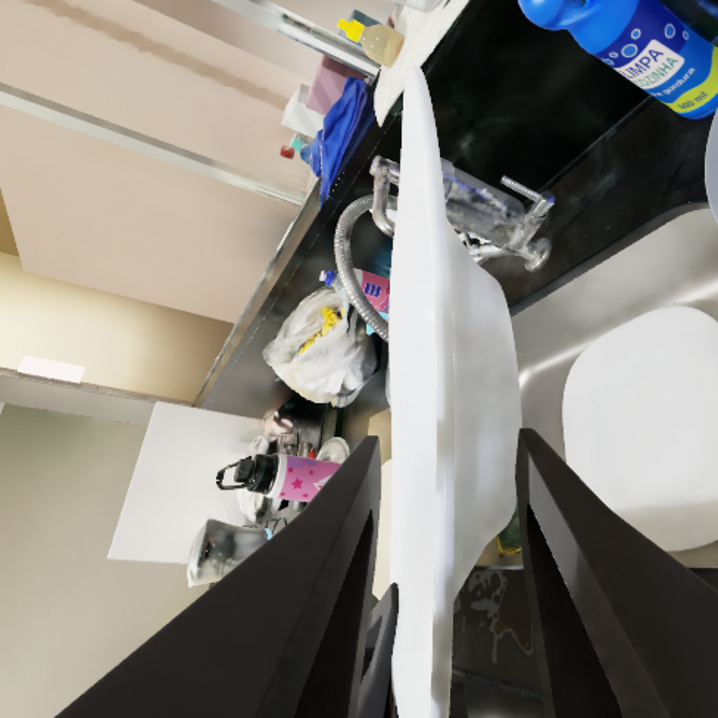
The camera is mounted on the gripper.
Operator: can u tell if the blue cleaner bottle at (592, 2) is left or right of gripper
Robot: Right
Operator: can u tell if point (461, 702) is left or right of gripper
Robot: Right
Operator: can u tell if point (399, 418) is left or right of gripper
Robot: Left
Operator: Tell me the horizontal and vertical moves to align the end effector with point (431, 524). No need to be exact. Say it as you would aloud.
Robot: Left by zero centimetres and down by twelve centimetres
